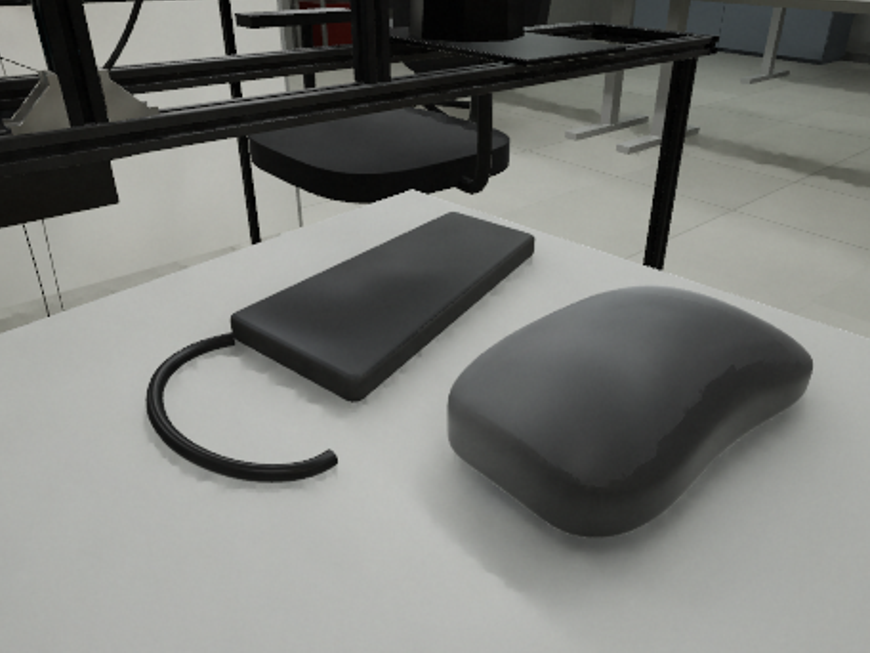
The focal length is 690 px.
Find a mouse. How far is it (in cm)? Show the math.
Position in the image: (538, 421)
Edges: (556, 311), (696, 479)
Apparent span = √((696 - 556)² + (479 - 311)²) = 219 px
True span ≈ 5.7 cm
Distance from the camera = focal length · true span / apparent span = 690 · 5.7 / 219 = 18.0 cm
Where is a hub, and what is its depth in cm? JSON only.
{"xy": [399, 277], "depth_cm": 27.3}
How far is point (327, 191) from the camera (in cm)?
123.0
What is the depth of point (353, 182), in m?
1.201
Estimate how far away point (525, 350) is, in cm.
18.1
